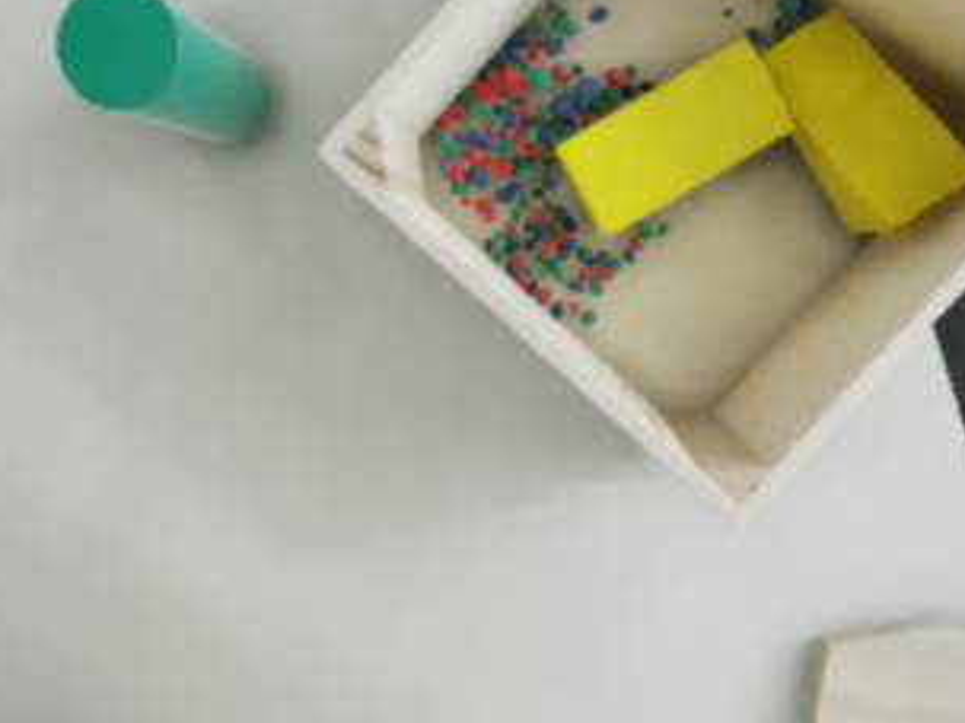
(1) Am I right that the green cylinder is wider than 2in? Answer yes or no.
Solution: no
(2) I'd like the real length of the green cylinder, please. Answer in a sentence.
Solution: That's around 2.4in.
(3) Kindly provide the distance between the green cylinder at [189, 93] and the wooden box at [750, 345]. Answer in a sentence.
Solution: The distance is about 6.7in.
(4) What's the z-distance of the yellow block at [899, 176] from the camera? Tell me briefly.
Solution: About 8.2in from the camera.
